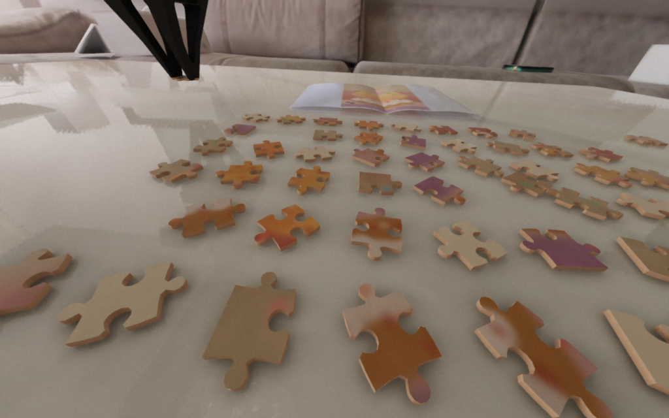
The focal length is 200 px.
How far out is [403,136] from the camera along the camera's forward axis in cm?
15.9

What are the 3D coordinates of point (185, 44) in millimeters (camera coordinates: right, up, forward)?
(-684, 753, 929)

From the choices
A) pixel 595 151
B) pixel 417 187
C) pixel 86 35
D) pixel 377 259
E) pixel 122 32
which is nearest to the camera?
pixel 377 259

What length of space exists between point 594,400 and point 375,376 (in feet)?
0.15

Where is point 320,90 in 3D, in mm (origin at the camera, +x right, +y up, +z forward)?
(-20, 166, 283)

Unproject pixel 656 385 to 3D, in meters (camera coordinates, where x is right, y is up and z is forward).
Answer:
(0.070, -0.038, 0.044)

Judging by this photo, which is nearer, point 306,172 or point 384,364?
point 384,364

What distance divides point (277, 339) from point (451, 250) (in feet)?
0.20

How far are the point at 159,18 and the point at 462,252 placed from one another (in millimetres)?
274

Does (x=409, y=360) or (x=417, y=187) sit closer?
(x=409, y=360)

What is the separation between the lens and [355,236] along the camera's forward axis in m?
0.07

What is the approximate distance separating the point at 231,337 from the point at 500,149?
0.19m

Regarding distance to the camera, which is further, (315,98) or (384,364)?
(315,98)

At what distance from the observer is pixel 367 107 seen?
21.9 cm

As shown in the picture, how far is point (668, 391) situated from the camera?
4.4cm

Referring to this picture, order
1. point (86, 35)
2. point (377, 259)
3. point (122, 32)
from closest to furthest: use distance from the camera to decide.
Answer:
point (377, 259) → point (122, 32) → point (86, 35)

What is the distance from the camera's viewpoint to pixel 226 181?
0.331 ft

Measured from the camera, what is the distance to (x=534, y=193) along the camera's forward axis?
10.3cm

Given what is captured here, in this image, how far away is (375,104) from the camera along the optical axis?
23.5cm

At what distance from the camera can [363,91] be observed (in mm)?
287

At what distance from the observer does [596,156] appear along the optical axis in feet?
0.47

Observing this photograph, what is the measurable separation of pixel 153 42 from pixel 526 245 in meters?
0.31

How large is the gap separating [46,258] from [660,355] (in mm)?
171
